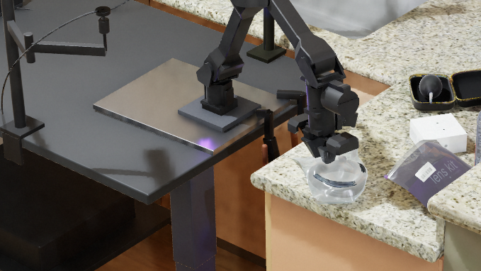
In reality, the black rubber bulb blower near column 426, row 83 is 0.06 metres wide.
The depth of the black rubber bulb blower near column 426, row 83 is 3.92 metres.
